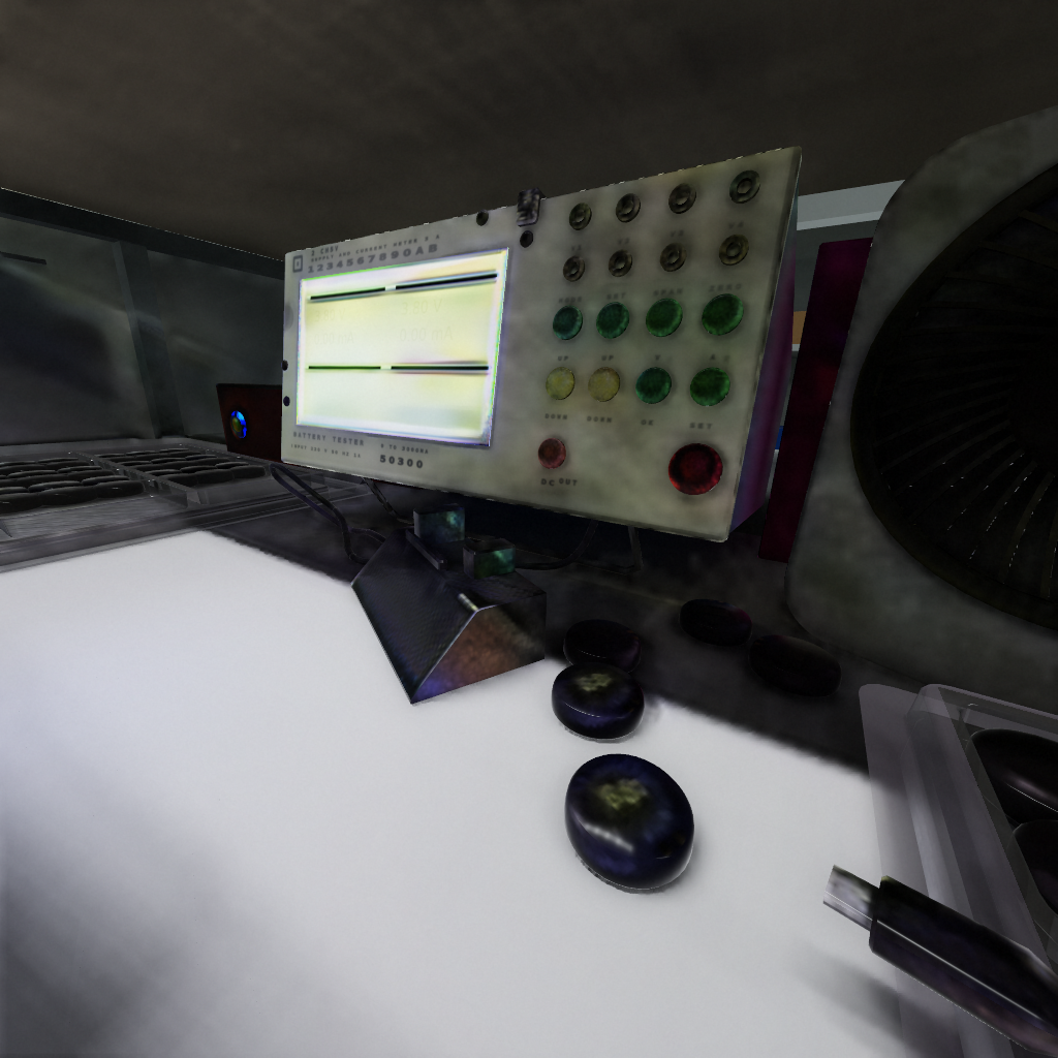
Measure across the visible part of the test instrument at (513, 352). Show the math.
True span ≈ 30.2 cm
Edge pixels: (283, 344), (791, 363)
Apparent span = sqrt((791 - 283)^2 + (363 - 344)^2) = 508 px
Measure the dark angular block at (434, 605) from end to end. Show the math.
True span ≈ 6.7 cm
Edge pixels: (376, 635), (515, 565)
Apparent span = sqrt((515 - 376)^2 + (635 - 565)^2) = 156 px
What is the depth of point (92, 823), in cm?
10.8
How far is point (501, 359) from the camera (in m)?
0.208
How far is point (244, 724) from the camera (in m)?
0.141
